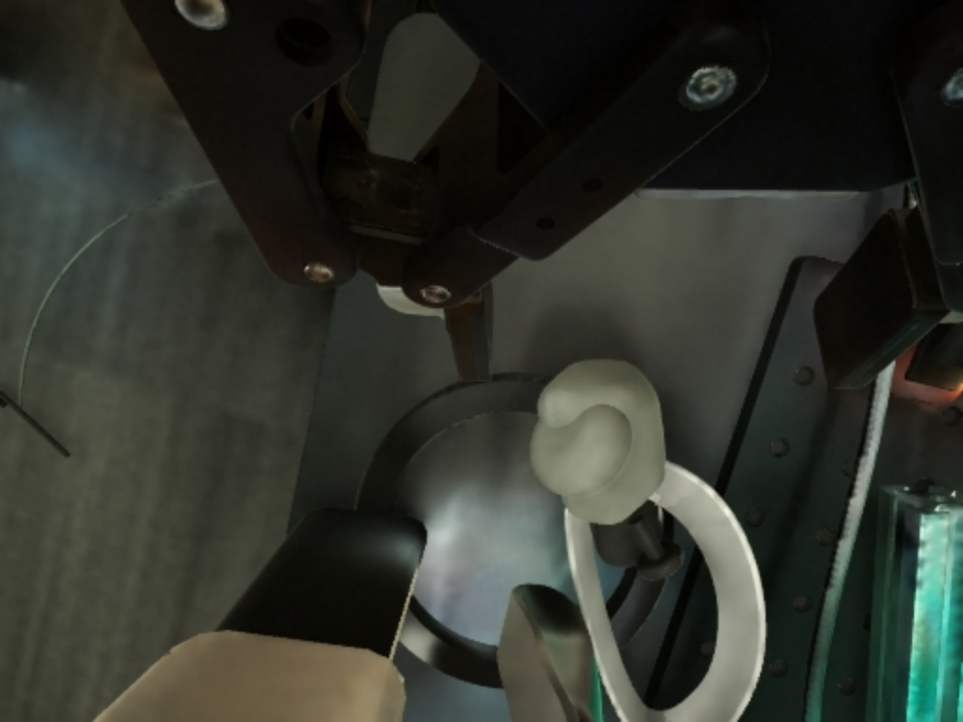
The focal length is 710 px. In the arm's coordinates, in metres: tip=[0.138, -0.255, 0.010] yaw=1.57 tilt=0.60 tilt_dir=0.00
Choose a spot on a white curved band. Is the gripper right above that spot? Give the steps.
White curved band: pixel (606, 461)
Where the gripper would land: (605, 329)
Offset right in the image ~ -0.007 m
Offset up in the image ~ -0.028 m
Image right, in the arm's axes = (cos(yaw), sin(yaw)) = (cos(1.57), sin(1.57)) = (0.001, 1.000)
Image up, in the arm's axes = (-sin(yaw), cos(yaw)) = (-1.000, 0.001)
Move = offset right * image right + offset up * image up = -0.007 * (0.001, 1.000) + (-0.028) * (-1.000, 0.001) = (0.028, -0.007) m
Goal = tip + move = (0.138, -0.255) + (0.028, -0.007) = (0.166, -0.262) m
Distance to move = sqrt(0.028**2 + (-0.007)**2) = 0.029 m
Lined up (within 0.02 m)? 0.029 >= 0.02, so no
